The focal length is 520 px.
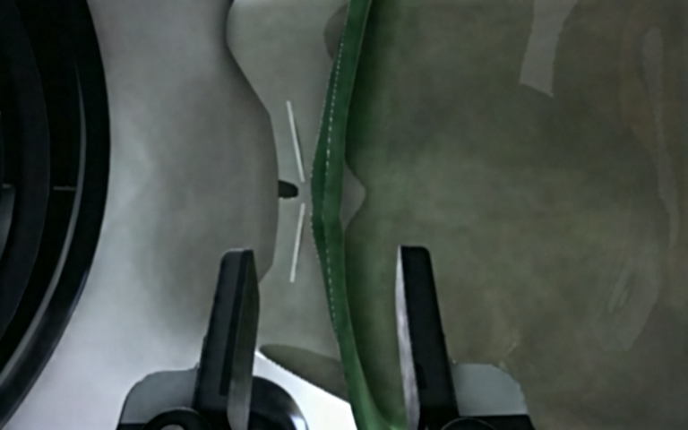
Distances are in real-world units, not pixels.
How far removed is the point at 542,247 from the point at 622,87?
50mm

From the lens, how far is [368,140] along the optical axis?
7.48 inches

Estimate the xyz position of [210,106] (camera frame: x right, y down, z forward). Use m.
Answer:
(-0.055, -0.045, 0.214)

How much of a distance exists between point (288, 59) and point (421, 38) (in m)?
0.058

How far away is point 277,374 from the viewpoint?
27.3 centimetres

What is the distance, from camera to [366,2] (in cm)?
15.3

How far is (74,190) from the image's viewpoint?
16.3 centimetres

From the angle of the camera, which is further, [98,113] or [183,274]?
[183,274]

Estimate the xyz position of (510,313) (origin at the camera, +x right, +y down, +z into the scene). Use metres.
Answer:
(0.052, 0.031, 0.163)

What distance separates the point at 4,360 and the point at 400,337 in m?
0.119

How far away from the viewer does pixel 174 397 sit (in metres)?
0.091

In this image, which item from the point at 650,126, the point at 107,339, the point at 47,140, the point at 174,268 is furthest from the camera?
the point at 174,268

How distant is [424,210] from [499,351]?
0.172 ft

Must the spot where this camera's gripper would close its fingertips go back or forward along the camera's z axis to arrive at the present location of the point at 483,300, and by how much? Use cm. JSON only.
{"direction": "forward", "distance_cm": 4.8}

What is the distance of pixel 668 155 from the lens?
132mm

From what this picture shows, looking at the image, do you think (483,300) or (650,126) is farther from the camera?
(483,300)

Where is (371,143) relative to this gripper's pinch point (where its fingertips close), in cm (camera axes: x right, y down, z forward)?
(1.3, -4.0, 6.9)

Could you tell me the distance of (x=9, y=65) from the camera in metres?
0.142

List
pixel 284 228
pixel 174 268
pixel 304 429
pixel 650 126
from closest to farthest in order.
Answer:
pixel 650 126 → pixel 174 268 → pixel 284 228 → pixel 304 429

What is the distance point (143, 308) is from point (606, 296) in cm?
15.9

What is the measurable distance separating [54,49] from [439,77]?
11.7cm

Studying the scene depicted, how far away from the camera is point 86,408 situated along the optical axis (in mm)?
182

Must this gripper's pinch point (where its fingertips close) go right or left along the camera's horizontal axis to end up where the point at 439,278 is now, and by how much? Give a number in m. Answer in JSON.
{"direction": "right", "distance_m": 0.036}

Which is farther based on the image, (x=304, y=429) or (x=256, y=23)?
(x=304, y=429)

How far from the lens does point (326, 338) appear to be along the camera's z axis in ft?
0.676

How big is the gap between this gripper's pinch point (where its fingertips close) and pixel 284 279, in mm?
106

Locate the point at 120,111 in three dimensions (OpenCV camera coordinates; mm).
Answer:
(-77, -36, 180)
